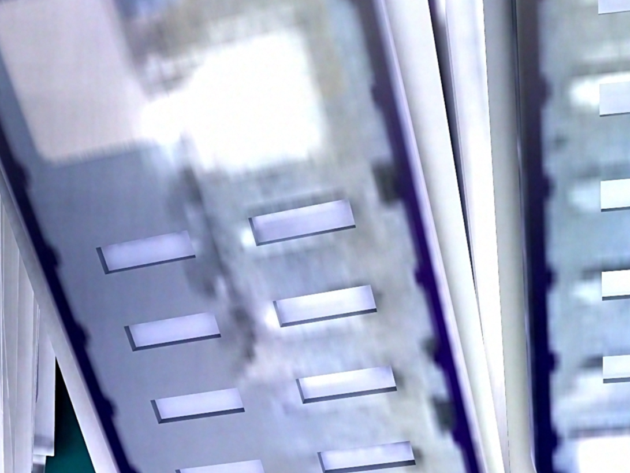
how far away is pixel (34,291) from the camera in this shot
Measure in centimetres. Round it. 17 centimetres
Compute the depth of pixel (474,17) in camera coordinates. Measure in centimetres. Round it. 14 centimetres
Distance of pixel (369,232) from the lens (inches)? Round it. 6 inches
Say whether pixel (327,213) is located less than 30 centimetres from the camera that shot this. yes
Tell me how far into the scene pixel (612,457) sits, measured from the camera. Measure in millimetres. 159 millimetres
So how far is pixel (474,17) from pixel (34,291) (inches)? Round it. 4 inches
